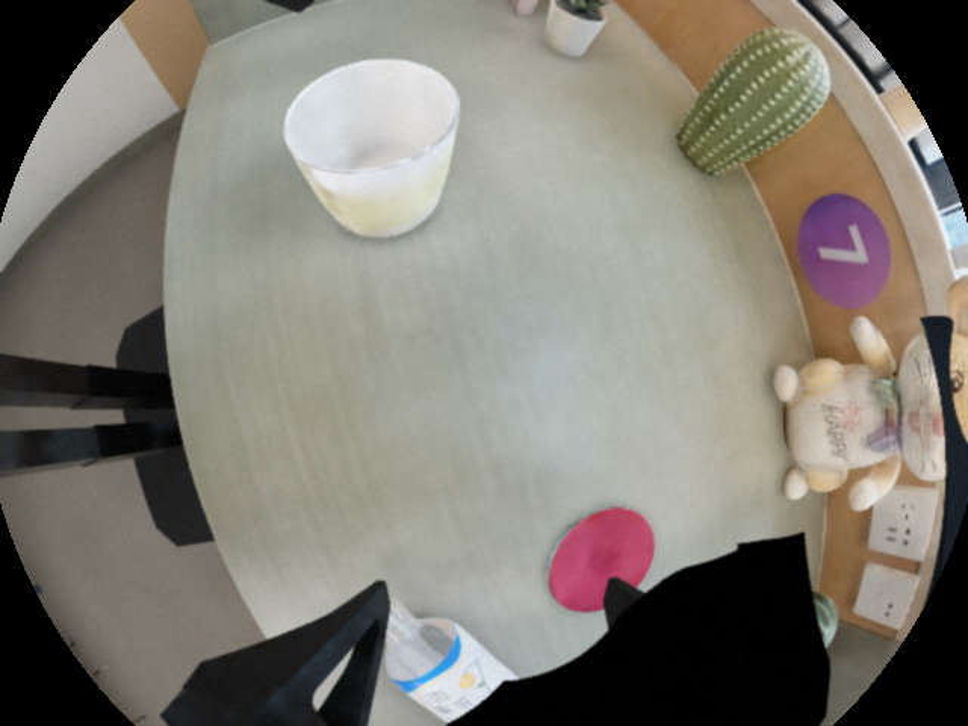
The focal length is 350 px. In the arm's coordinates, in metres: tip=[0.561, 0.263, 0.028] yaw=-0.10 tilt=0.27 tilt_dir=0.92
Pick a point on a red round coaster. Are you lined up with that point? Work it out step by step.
Red round coaster: pixel (584, 577)
Going straight down, the gripper lands at: (467, 507)
Offset right in the picture ~ 0.084 m
Offset up in the picture ~ -0.063 m
Picture right, in the arm's axes = (cos(yaw), sin(yaw)) = (cos(-0.10), sin(-0.10)) = (0.995, -0.100)
Picture up, in the arm's axes = (-sin(yaw), cos(yaw)) = (0.100, 0.995)
Move = offset right * picture right + offset up * picture up = 0.084 * (0.995, -0.100) + (-0.063) * (0.100, 0.995) = (0.077, -0.071) m
Goal = tip + move = (0.561, 0.263) + (0.077, -0.071) = (0.638, 0.192) m
Length of the move = sqrt(0.077**2 + (-0.071)**2) = 0.105 m
Lined up (within 0.02 m)? 0.105 >= 0.02, so no
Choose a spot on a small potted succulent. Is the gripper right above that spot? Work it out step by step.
Small potted succulent: pixel (573, 40)
Going straight down, the gripper lands at: (467, 507)
Offset right in the picture ~ 0.102 m
Offset up in the picture ~ 0.425 m
Picture right, in the arm's axes = (cos(yaw), sin(yaw)) = (cos(-0.10), sin(-0.10)) = (0.995, -0.100)
Picture up, in the arm's axes = (-sin(yaw), cos(yaw)) = (0.100, 0.995)
Move = offset right * picture right + offset up * picture up = 0.102 * (0.995, -0.100) + 0.425 * (0.100, 0.995) = (0.144, 0.413) m
Goal = tip + move = (0.561, 0.263) + (0.144, 0.413) = (0.705, 0.676) m
Length of the move = sqrt(0.144**2 + 0.413**2) = 0.437 m
Lined up (within 0.02 m)? 0.437 >= 0.02, so no
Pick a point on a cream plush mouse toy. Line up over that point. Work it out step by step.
Cream plush mouse toy: pixel (831, 401)
Going straight down, the gripper lands at: (467, 507)
Offset right in the picture ~ 0.307 m
Offset up in the picture ~ 0.056 m
Picture right, in the arm's axes = (cos(yaw), sin(yaw)) = (cos(-0.10), sin(-0.10)) = (0.995, -0.100)
Picture up, in the arm's axes = (-sin(yaw), cos(yaw)) = (0.100, 0.995)
Move = offset right * picture right + offset up * picture up = 0.307 * (0.995, -0.100) + 0.056 * (0.100, 0.995) = (0.311, 0.025) m
Goal = tip + move = (0.561, 0.263) + (0.311, 0.025) = (0.872, 0.288) m
Length of the move = sqrt(0.311**2 + 0.025**2) = 0.312 m
Already lined up (within 0.02 m)? 0.312 >= 0.02, so no
